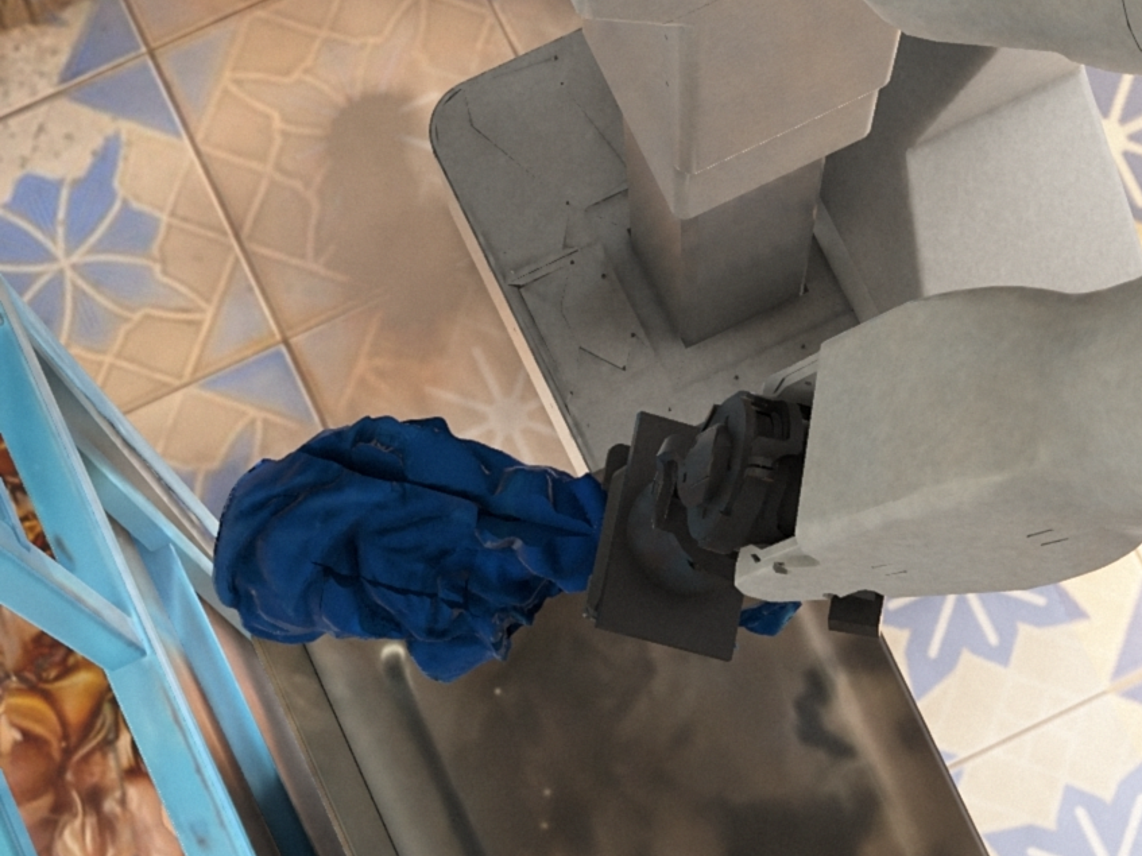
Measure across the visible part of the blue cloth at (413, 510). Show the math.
True size ≈ 11.1 cm
Endpoints: (383, 638), (437, 416)
Apparent size = √((437 − 383)² + (638 − 416)²) = 228 px
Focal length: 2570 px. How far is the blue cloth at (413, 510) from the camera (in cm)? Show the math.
Depth = focal length × true size / apparent size = 2570 × 11.1 / 228 = 125.1 cm
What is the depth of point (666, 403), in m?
2.27
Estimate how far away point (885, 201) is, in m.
2.12
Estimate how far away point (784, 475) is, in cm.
102.7
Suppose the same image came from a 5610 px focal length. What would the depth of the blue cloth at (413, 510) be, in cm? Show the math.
Depth = focal length × true size / apparent size = 5610 × 11.1 / 228 = 273.1 cm
